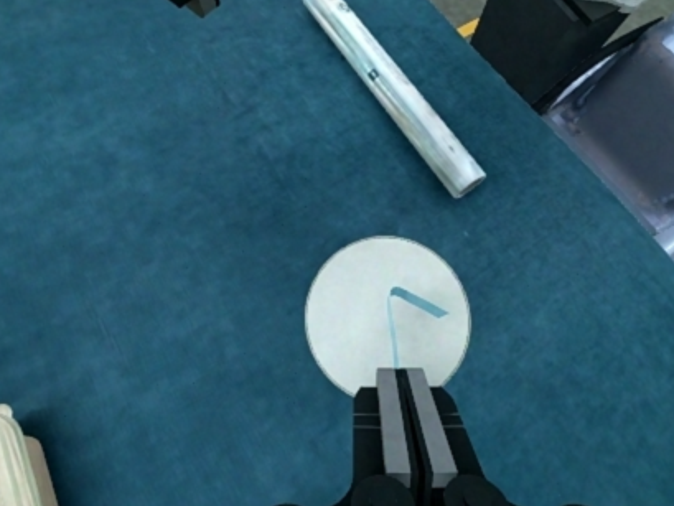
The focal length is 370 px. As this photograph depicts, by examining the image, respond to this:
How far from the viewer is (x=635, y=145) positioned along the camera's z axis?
0.500 metres

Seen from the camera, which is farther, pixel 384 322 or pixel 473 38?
pixel 473 38

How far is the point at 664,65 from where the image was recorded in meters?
0.416

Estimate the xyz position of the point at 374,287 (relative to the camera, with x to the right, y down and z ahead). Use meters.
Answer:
(0.017, 0.015, 0.160)

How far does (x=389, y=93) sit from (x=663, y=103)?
35.2 centimetres

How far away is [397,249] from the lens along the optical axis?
16.4cm

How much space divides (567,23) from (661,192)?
26.8 centimetres

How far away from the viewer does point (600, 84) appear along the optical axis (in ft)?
1.641

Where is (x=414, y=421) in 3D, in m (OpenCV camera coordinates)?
(0.019, 0.041, 0.092)

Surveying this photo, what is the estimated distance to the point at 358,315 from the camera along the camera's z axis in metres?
0.157

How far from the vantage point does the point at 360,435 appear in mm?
93

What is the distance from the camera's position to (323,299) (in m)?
0.159

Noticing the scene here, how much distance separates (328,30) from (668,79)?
405 mm

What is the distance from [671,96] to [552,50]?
15.3 centimetres

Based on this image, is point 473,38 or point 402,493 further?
point 473,38

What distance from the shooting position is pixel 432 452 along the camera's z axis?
3.29 inches

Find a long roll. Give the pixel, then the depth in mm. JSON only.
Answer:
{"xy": [365, 45], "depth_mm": 393}

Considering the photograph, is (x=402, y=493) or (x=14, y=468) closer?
(x=402, y=493)
